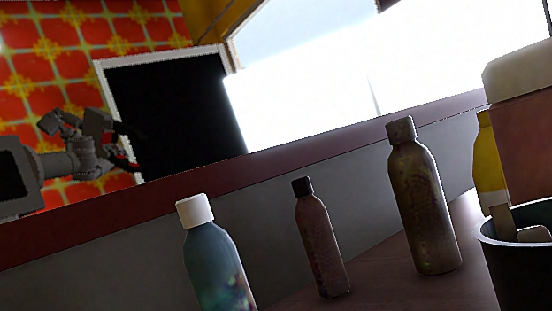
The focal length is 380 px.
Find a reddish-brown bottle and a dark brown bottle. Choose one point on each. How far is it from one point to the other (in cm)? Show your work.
Reddish-brown bottle: at (330, 265), depth ≈ 45.4 cm
Dark brown bottle: at (415, 167), depth ≈ 41.1 cm
Offset across the image ≈ 14.0 cm
Depth offset = 45.4 - 41.1 = 4.3 cm
Straight-line distance = √(offset across the image² + depth offset²) = √(14.0² + 4.3²) = 14.6 cm
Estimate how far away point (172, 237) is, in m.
0.44
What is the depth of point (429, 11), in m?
0.79
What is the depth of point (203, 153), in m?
0.48
